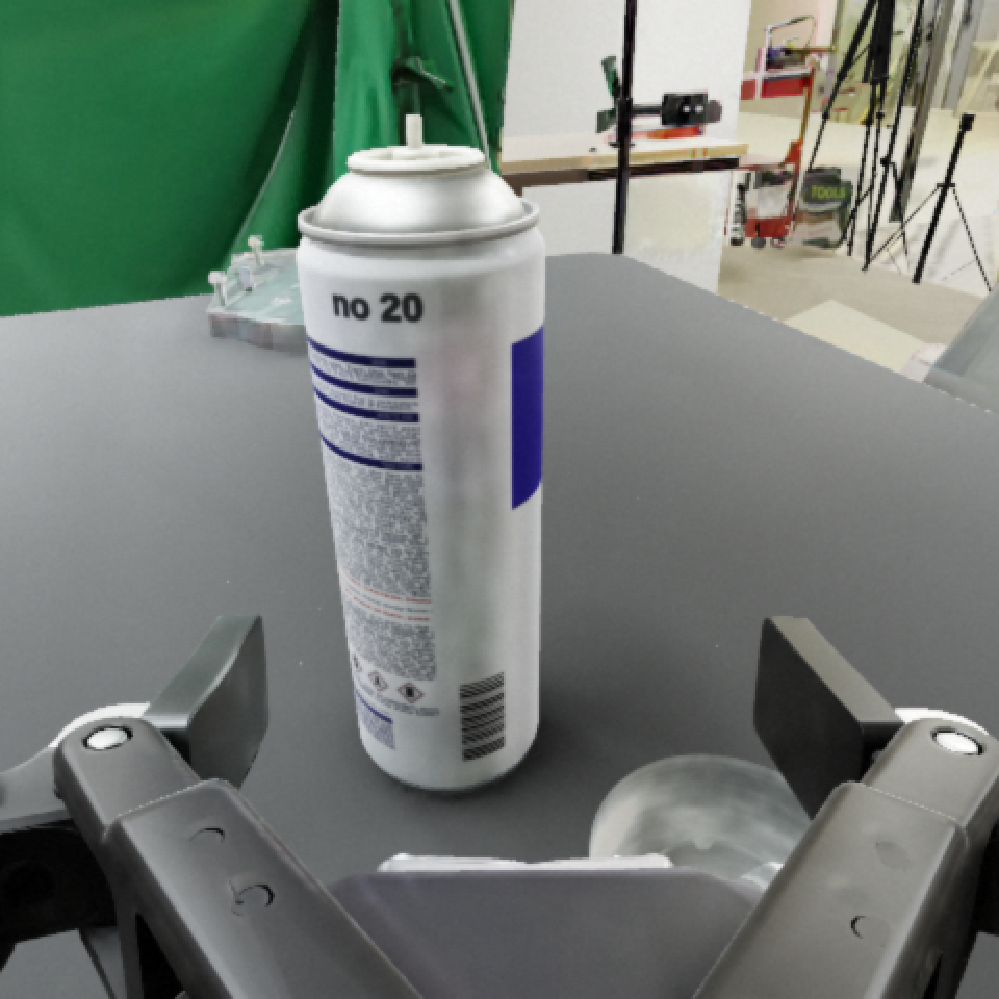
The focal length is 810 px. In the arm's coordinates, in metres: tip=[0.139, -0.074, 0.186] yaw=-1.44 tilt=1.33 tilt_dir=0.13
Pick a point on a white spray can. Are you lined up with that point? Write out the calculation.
White spray can: at (440, 354)
Where the gripper would land if lowered vertically: (508, 958)
Gap right in the picture ≈ -0.012 m
Gap up in the picture ≈ 0.050 m
Picture right, in the arm's axes = (cos(yaw), sin(yaw)) = (cos(-1.44), sin(-1.44)) = (0.130, -0.991)
Picture up, in the arm's axes = (-sin(yaw), cos(yaw)) = (0.991, 0.130)
Move = gap right × picture right + gap up × picture up = -0.012 × (0.130, -0.991) + 0.050 × (0.991, 0.130) = (0.048, 0.018) m
Goal = tip + move = (0.139, -0.074) + (0.048, 0.018) = (0.187, -0.056) m
Distance to move = √(0.048² + 0.018²) = 0.051 m
Lined up (within 0.02 m)? 0.051 ≥ 0.02, so no
